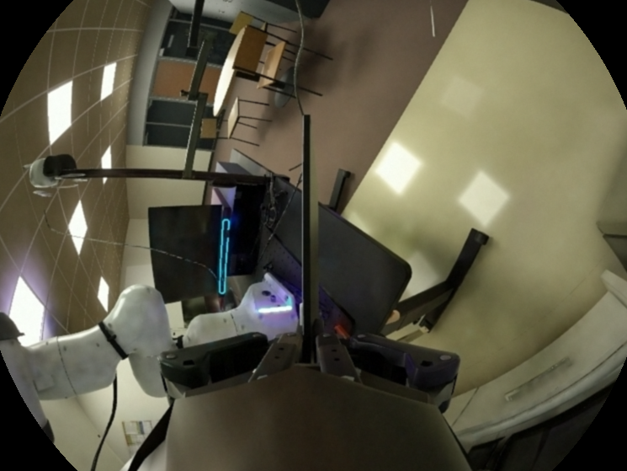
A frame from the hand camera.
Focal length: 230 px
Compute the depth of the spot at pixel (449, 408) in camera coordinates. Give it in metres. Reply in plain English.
In camera coordinates, the spot at pixel (449, 408) has a depth of 0.678 m.

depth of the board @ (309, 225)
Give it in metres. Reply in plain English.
From where the picture was taken, the board @ (309, 225) is about 0.131 m away.

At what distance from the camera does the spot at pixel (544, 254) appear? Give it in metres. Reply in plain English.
Looking through the camera, the spot at pixel (544, 254) is about 0.572 m away.

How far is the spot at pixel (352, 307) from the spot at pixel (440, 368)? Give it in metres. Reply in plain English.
The 3D distance between the spot at pixel (352, 307) and the spot at pixel (440, 368) comes to 0.365 m.

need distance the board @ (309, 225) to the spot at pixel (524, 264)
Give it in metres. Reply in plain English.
Straight-line distance, the board @ (309, 225) to the spot at pixel (524, 264): 0.997 m.

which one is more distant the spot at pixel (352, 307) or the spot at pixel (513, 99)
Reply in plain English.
Between the spot at pixel (352, 307) and the spot at pixel (513, 99), the one lying at greater depth is the spot at pixel (513, 99).

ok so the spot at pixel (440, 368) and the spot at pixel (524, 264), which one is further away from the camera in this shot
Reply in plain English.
Given the spot at pixel (440, 368) and the spot at pixel (524, 264), the farther one from the lens is the spot at pixel (524, 264).

